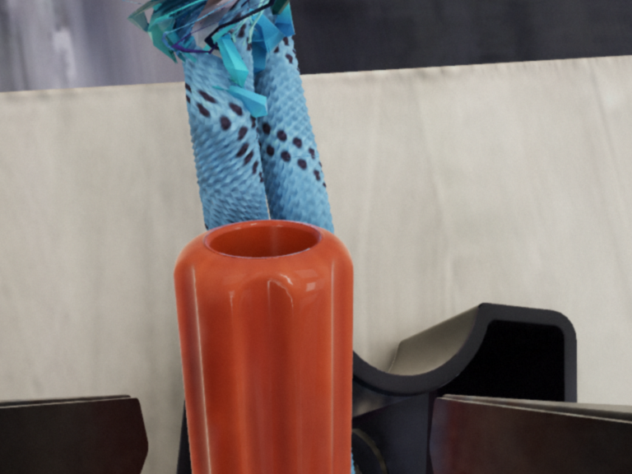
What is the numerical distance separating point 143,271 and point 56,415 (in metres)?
0.114

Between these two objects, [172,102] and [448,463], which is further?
[172,102]

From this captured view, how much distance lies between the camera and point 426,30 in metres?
1.243

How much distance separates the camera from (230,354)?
86 mm

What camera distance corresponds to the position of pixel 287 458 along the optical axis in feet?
0.304

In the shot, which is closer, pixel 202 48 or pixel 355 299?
pixel 202 48

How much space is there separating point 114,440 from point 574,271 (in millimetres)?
189

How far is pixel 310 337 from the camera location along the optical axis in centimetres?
8.6

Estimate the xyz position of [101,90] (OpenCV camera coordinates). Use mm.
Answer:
(-67, -45, 183)

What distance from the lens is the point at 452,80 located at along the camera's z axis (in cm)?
21.9

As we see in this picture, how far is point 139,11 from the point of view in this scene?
9.1cm

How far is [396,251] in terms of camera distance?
20.1 centimetres

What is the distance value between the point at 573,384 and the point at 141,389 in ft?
0.392

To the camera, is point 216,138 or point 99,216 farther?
point 99,216

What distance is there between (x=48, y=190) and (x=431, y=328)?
0.392 feet

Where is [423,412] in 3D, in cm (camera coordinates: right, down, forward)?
(3.5, 5.8, 19.0)

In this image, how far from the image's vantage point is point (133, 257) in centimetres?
17.7
